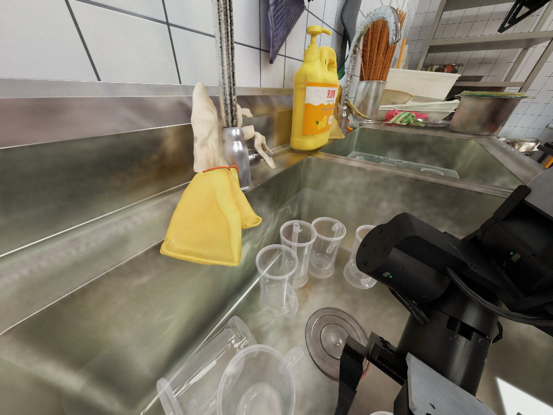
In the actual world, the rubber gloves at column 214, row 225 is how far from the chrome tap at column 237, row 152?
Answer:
Approximately 0.116 metres.
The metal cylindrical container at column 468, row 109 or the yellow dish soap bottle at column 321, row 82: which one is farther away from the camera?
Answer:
The metal cylindrical container is the more distant one.
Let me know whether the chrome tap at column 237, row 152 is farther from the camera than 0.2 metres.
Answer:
yes
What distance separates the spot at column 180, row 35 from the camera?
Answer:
That's 0.256 metres.
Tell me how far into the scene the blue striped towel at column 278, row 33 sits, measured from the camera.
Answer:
Close to 0.379 metres.
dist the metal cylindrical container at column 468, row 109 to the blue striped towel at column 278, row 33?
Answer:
Best guess: 0.807 metres.
